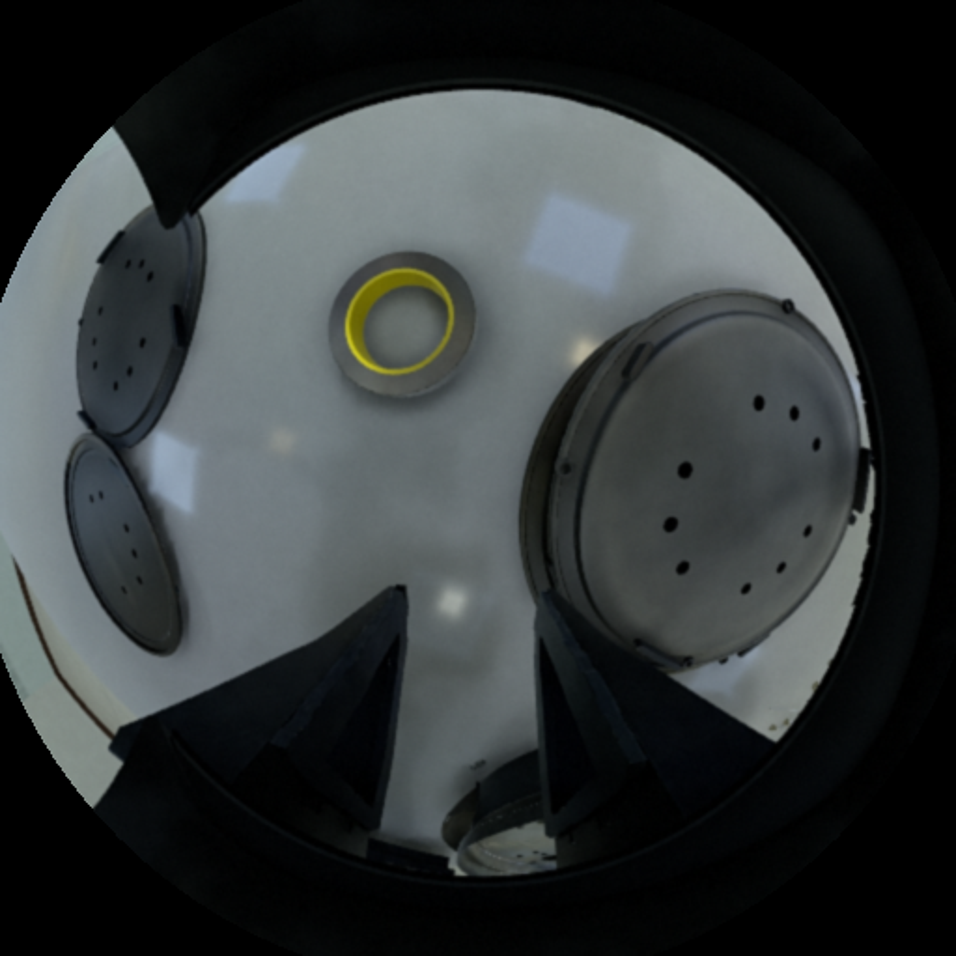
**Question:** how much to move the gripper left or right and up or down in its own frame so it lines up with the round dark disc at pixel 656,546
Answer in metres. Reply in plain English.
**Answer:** The sideways and vertical offset from the gripper's axis to the round dark disc at pixel 656,546 is 0.082 metres right and 0.015 metres down.

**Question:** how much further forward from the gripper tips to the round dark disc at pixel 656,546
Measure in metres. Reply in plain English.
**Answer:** 0.048 metres or so.

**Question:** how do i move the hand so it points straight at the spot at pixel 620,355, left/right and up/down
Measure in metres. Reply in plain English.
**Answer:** Roughly 0.057 metres right and 0.065 metres up.

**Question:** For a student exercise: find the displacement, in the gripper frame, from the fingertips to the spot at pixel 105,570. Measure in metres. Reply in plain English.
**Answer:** You'd move 0.360 metres left, 0.087 metres down and 0.058 metres forward.

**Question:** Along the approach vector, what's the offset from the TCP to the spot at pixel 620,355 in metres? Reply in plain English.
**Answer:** Something like 0.064 metres.

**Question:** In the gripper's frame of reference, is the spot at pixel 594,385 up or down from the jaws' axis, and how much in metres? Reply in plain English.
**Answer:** Roughly 0.053 metres up.

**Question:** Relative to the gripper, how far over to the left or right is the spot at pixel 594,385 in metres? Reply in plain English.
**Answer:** It comes to 0.046 metres right.

